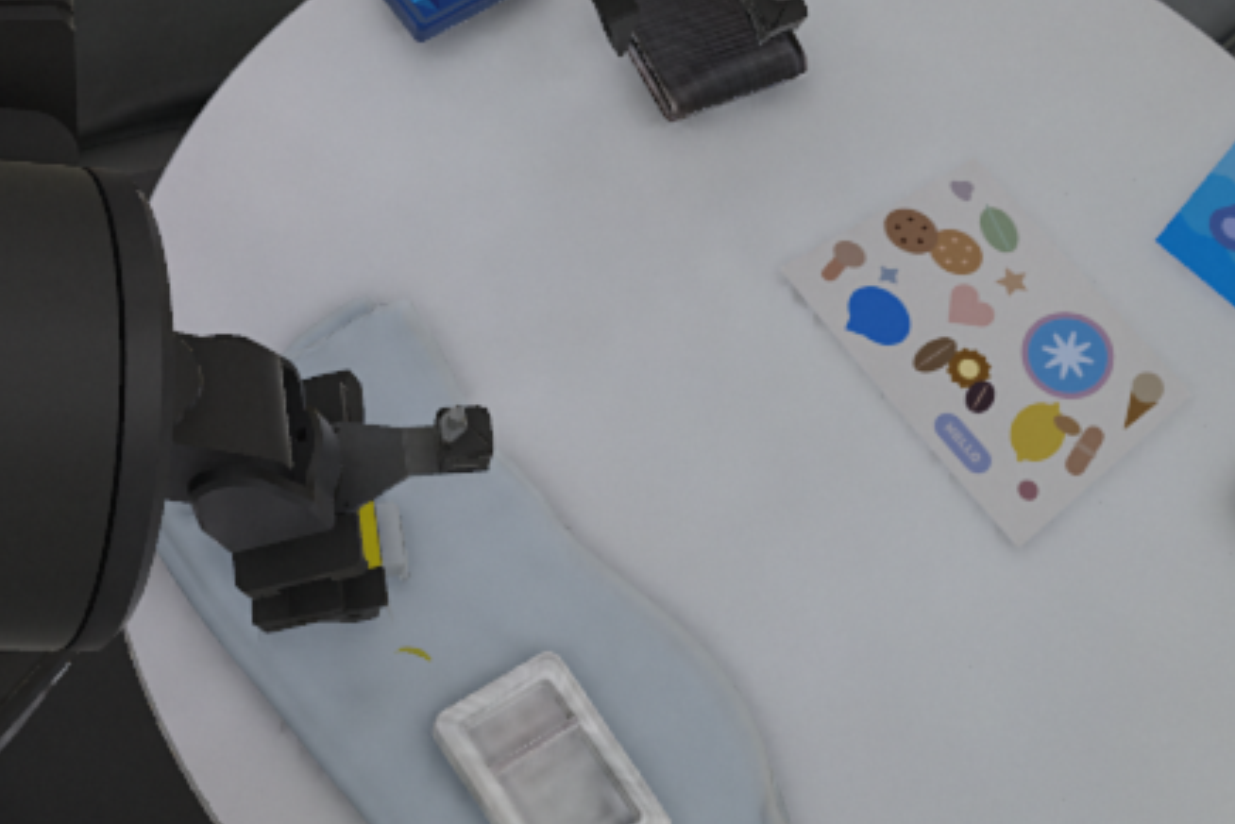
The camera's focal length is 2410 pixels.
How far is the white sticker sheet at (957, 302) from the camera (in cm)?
140.2
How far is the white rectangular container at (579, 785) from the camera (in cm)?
124.5
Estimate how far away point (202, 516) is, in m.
1.104
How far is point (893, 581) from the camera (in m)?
1.324
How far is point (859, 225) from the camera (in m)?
1.413
